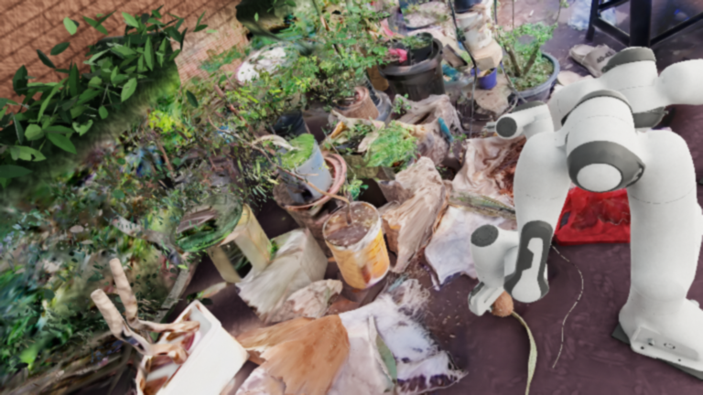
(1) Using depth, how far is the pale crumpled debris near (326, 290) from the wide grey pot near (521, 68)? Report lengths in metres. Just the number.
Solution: 1.17
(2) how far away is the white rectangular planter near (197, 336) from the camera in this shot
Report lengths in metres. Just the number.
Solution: 1.41
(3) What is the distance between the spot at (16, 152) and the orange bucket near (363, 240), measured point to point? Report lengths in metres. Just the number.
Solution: 1.02
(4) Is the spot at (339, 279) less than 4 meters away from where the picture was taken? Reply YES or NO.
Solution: YES
